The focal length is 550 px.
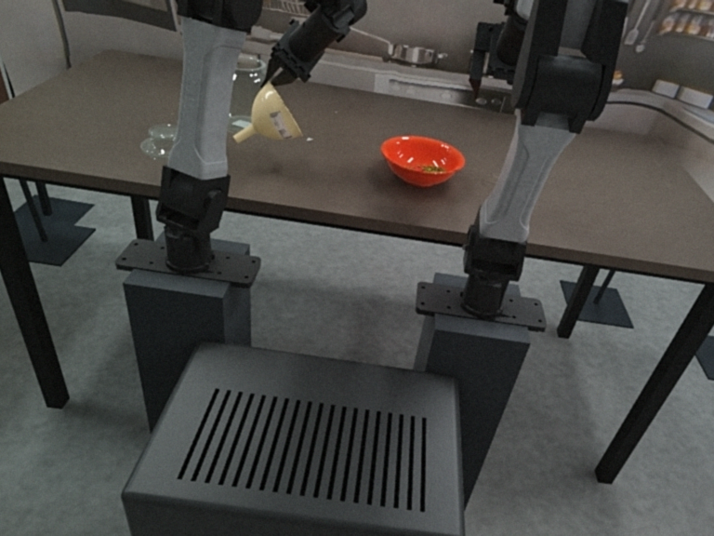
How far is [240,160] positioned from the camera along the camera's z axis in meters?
1.13

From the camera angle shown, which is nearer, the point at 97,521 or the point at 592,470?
the point at 97,521

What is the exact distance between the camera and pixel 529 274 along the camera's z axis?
2.22m

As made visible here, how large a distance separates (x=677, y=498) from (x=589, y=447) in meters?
0.25

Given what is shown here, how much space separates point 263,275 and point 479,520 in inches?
44.13

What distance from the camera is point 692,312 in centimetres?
112.5

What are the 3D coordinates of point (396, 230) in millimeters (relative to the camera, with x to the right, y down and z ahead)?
(74, -70, 1014)

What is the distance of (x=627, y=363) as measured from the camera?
1.84m

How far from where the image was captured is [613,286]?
221.4cm

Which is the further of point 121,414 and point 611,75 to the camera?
point 121,414

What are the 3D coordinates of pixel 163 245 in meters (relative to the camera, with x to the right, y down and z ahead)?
(-0.297, -0.035, 0.872)

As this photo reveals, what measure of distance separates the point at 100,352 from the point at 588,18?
157.2cm

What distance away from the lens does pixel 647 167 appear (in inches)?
53.47

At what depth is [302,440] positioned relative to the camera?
2.342 ft

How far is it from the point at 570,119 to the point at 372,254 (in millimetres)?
1645

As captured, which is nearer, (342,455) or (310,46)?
(342,455)

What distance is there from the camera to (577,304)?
1.82m
